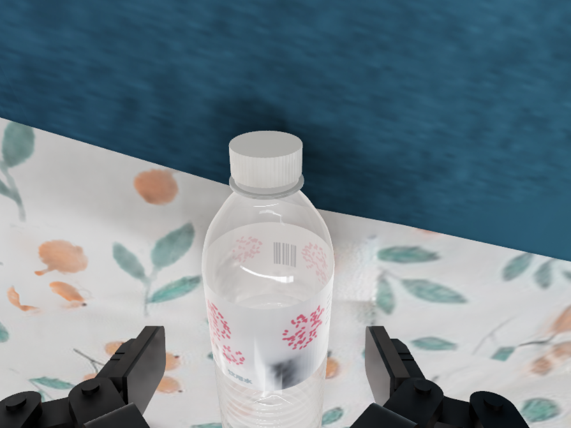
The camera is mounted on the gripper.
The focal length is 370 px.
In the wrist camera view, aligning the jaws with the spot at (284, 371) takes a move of 1cm right and 2cm down.
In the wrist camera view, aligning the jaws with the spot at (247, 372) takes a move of 1cm left and 2cm down.
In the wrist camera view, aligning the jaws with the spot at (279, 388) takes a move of 1cm right and 3cm down.
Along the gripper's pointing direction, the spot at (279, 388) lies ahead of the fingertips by 1cm.
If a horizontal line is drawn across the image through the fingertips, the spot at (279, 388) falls below it.
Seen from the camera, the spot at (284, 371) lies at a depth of 17cm.
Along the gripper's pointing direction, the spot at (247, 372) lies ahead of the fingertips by 1cm.
